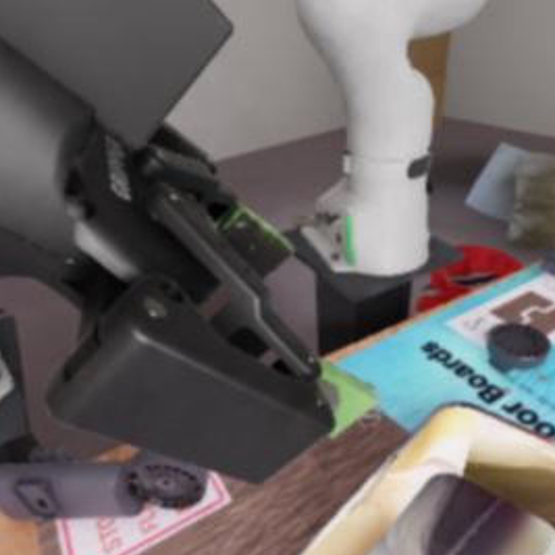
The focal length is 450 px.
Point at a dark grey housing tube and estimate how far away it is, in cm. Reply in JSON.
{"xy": [169, 489], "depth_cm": 36.3}
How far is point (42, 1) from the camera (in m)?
0.075
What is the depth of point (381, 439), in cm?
41.9
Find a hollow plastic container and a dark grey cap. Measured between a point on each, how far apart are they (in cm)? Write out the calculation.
Hollow plastic container: pixel (533, 518), depth ≈ 34.7 cm
Dark grey cap: pixel (535, 350), depth ≈ 46.0 cm
Difference across the image ≈ 14.0 cm
Depth difference = 46.0 - 34.7 = 11.3 cm
Distance = sqrt(difference across the image^2 + depth difference^2) = sqrt(14.0^2 + 11.3^2) = 18.0 cm
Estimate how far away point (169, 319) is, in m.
0.083
